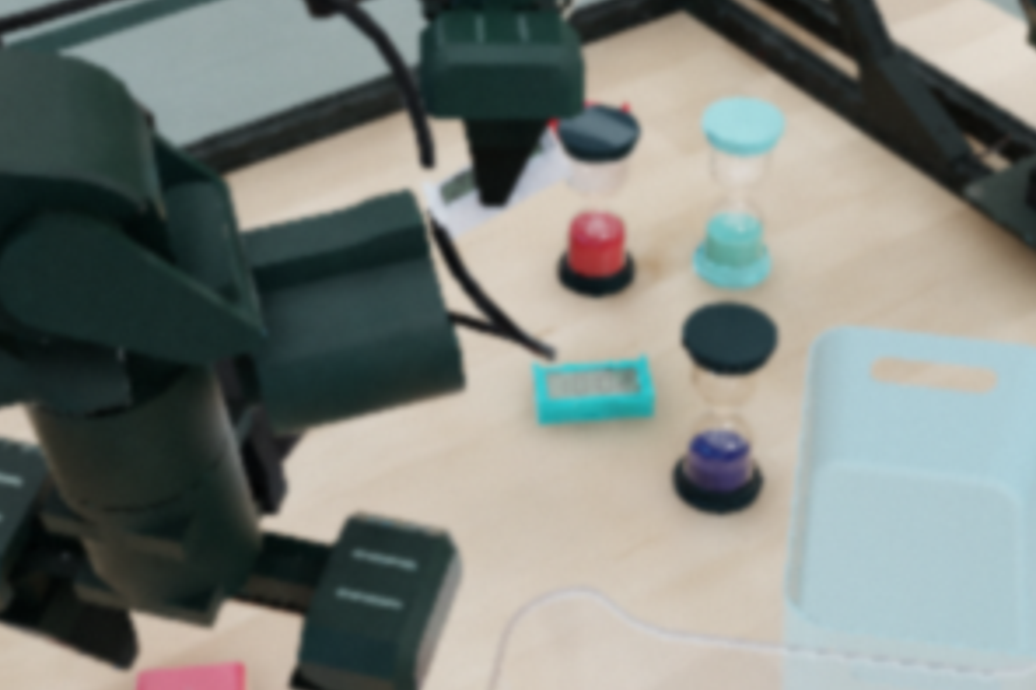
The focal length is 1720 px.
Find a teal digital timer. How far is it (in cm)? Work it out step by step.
Position in the image: (575, 401)
Edges: (535, 393), (654, 385)
Size in the image = √((654 − 535)² + (393 − 385)²) = 119 px
Real size ≈ 6.4 cm
Depth = focal length × real size / size in the image = 1720 × 6.4 / 119 = 92.5 cm
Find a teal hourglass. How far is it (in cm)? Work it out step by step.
Position in the image: (733, 145)
Edges: (731, 287), (745, 98)
Size in the image = √((745 − 731)² + (287 − 98)²) = 190 px
Real size ≈ 11.0 cm
Depth = focal length × real size / size in the image = 1720 × 11.0 / 190 = 99.6 cm
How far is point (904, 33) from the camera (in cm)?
121.6
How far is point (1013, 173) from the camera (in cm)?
104.8
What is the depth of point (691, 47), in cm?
120.2
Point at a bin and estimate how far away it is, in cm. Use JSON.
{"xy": [957, 509], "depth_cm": 86.8}
